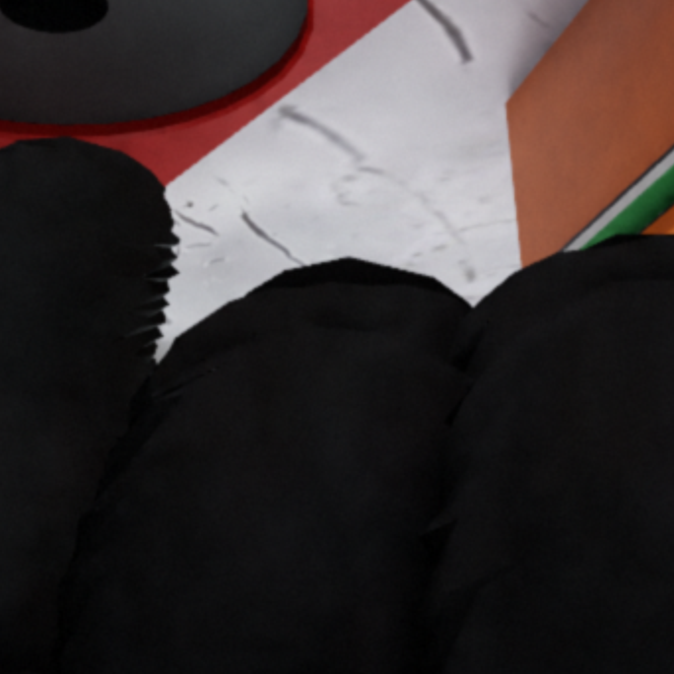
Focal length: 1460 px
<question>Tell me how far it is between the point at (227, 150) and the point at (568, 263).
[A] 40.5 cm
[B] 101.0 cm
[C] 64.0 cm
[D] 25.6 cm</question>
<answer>A</answer>
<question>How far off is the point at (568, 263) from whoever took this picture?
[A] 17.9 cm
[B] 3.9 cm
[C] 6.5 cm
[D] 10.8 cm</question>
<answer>C</answer>
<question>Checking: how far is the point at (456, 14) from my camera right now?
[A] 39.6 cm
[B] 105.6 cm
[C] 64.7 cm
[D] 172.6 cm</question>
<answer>A</answer>
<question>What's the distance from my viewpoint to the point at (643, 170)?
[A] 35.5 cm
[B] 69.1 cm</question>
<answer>A</answer>
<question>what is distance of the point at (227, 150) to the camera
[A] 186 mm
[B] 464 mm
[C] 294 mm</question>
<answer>B</answer>
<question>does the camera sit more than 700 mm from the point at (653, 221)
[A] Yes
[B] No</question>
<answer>B</answer>
